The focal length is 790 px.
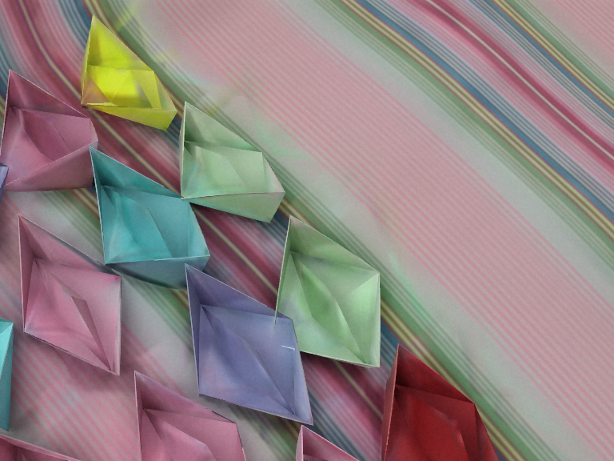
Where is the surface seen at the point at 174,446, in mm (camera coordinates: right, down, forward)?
(-48, 78, 285)

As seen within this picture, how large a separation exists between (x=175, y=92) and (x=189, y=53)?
0.077 ft

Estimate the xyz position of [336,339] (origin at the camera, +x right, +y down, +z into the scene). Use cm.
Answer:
(1.2, 4.3, 31.4)

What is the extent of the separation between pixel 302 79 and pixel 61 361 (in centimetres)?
17.0

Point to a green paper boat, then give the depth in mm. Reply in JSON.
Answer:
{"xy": [326, 294], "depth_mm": 305}

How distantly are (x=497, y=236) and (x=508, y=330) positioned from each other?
4.5 cm

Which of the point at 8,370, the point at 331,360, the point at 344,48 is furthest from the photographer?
the point at 344,48

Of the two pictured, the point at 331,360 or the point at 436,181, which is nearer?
the point at 331,360

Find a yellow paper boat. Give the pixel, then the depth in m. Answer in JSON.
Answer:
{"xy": [106, 90], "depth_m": 0.355}

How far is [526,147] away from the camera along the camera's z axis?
0.382 m

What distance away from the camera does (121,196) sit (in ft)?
1.052

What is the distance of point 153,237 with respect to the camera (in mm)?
313

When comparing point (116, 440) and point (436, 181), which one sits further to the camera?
point (436, 181)

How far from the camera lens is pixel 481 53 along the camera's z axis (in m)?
0.405

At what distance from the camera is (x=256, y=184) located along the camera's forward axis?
0.341 m

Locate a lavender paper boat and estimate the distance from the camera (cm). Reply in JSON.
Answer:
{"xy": [252, 378], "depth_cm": 30.0}

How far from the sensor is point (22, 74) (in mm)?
355

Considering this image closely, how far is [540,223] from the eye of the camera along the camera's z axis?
1.188 ft

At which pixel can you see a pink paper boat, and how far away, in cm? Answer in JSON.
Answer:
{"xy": [29, 145], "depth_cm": 33.9}

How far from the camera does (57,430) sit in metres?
0.290

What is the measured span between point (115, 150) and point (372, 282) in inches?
4.96
